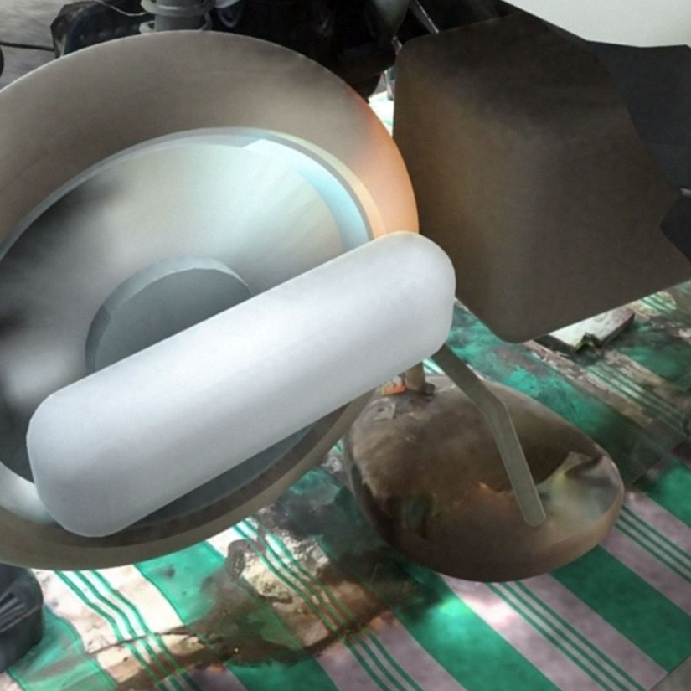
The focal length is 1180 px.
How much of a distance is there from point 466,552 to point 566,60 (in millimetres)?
508

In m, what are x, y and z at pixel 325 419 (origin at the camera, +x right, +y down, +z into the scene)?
(-0.019, 0.070, 1.119)

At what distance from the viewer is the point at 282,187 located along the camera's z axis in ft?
3.200

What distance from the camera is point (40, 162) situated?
0.812m

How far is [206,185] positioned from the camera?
3.063 feet

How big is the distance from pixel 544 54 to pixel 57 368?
1.635 ft

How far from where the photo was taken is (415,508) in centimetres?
126.1

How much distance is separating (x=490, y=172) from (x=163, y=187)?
0.272 m

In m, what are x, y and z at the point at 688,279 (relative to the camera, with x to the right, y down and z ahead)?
(0.331, -0.064, 1.137)

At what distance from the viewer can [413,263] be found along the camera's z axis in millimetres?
975

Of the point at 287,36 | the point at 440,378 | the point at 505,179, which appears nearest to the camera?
the point at 505,179

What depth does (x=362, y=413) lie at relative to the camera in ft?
4.565

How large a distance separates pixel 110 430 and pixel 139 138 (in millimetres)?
206

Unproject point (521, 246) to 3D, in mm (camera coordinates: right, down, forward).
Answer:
(148, -83, 994)

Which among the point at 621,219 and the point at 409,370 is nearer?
the point at 621,219

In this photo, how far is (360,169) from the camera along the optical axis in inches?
38.00

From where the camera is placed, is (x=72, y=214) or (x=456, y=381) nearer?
(x=72, y=214)

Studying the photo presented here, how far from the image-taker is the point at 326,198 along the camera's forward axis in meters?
1.003

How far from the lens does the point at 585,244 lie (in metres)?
1.022

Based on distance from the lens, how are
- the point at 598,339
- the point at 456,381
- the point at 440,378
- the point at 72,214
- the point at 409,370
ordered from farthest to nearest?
1. the point at 598,339
2. the point at 440,378
3. the point at 409,370
4. the point at 456,381
5. the point at 72,214

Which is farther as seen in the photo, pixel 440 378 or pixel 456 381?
pixel 440 378

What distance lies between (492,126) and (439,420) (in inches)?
18.49

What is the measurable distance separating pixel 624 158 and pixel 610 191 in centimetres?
3.0
